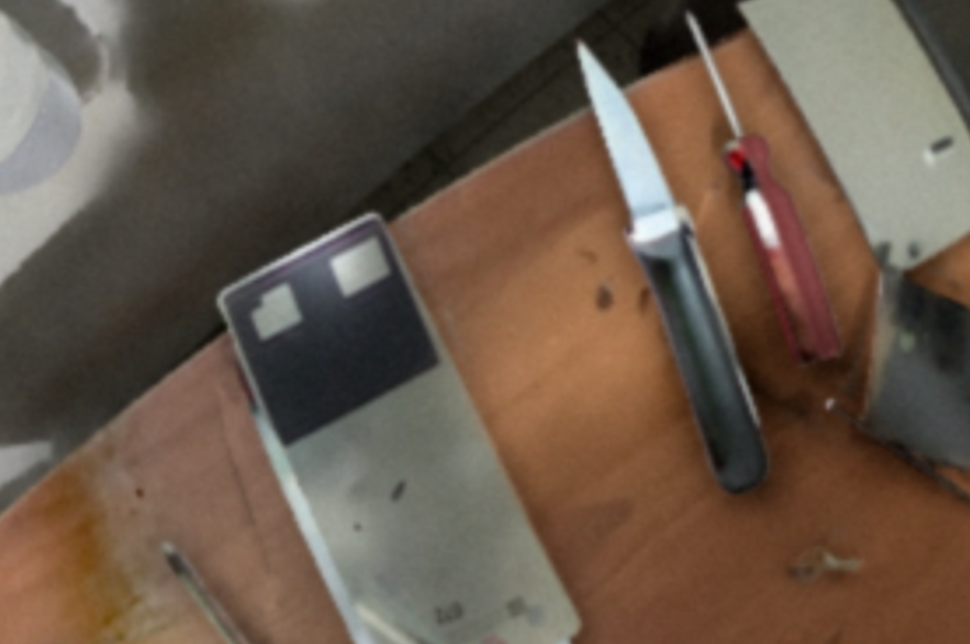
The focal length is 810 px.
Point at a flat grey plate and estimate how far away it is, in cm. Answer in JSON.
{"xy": [849, 106], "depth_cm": 27.0}
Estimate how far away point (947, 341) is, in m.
0.265
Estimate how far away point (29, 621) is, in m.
0.264
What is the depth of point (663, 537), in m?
0.265
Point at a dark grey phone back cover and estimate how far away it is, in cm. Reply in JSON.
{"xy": [961, 386], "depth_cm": 26.3}
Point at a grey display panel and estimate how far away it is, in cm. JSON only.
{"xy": [442, 624], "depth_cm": 25.9}
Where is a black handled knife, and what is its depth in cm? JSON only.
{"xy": [740, 470], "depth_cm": 25.4}
